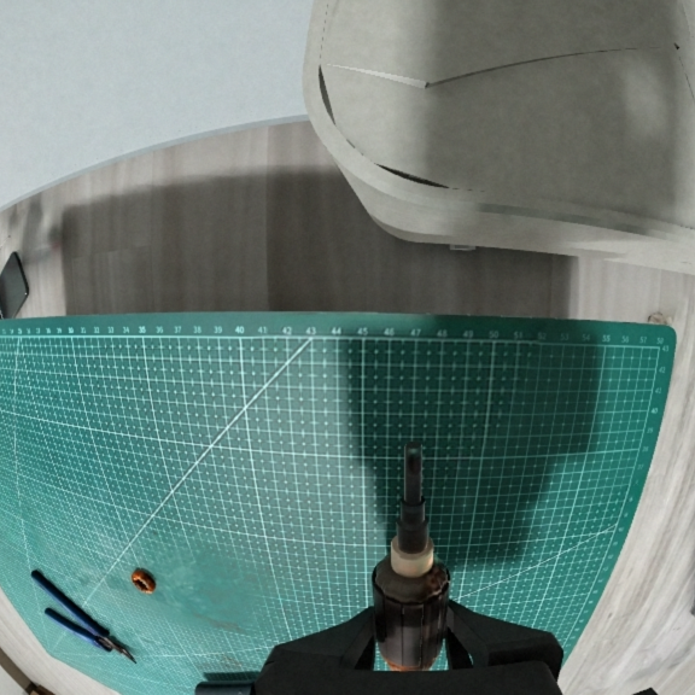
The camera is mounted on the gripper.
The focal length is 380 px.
For the blue handled cutting pliers, what's the left/right correction for the gripper?
Left 28.7 cm.
Compute the distance along the gripper's forward axis from the finger tips to the blue handled cutting pliers.
7.5 cm.
Point the gripper at the blue handled cutting pliers: going by the camera picture, up or down?
Down.
